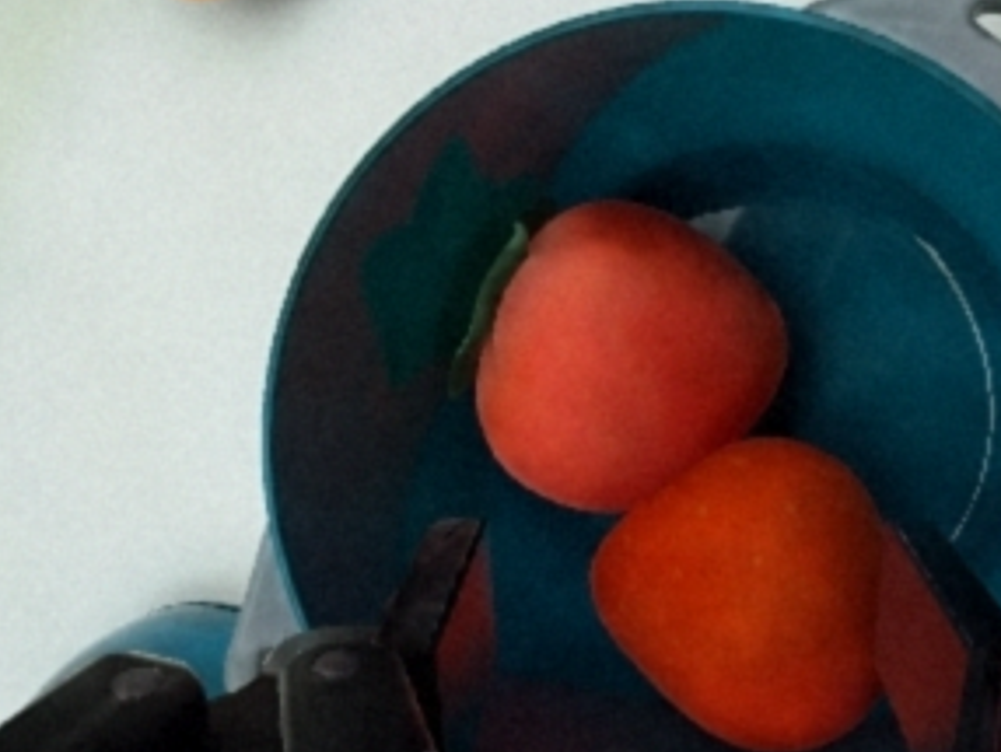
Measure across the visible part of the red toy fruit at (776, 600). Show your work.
True span ≈ 4.7 cm
Endpoints: (665, 489), (878, 702)
Span in the image = √((878 − 665)² + (702 − 489)²) = 301 px
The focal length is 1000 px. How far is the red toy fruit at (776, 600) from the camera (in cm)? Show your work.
Distance = focal length × true span ÷ span in the image = 1000 × 4.7 ÷ 301 = 15.6 cm
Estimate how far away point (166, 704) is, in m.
0.077
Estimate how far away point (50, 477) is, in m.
0.246
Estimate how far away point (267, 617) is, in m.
0.133
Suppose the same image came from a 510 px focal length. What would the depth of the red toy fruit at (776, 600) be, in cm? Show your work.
Distance = focal length × true span ÷ span in the image = 510 × 4.7 ÷ 301 = 8.0 cm
